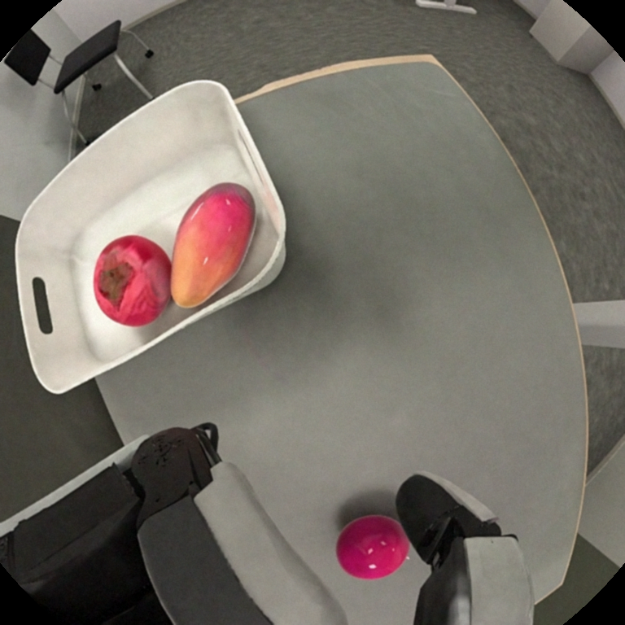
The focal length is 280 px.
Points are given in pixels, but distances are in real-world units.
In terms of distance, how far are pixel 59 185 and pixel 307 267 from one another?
0.938 feet

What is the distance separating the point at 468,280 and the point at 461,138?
0.182m

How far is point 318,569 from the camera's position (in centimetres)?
25.0

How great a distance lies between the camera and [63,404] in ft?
1.063

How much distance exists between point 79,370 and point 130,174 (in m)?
0.220

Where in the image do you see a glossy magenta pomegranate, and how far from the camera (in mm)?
[368, 550], 184 mm

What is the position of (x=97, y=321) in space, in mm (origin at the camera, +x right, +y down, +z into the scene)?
(-256, 10, 259)

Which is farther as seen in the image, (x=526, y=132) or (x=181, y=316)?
(x=526, y=132)

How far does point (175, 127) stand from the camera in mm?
210

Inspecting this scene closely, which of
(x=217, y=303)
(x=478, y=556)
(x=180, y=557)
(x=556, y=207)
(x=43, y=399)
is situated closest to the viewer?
(x=180, y=557)

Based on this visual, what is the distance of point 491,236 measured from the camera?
25.5cm

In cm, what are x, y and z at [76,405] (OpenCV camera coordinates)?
(-43.3, 17.1, 35.4)

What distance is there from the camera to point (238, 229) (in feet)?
0.700

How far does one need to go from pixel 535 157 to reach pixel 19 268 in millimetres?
2006

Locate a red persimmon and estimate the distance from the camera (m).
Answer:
[116,277], 0.195 m

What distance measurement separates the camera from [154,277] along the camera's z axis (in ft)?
0.681

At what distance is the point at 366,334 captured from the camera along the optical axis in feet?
0.839

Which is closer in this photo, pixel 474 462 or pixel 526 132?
pixel 474 462

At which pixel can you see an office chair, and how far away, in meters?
(72,124), 0.836 meters

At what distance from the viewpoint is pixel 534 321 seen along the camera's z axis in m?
0.252
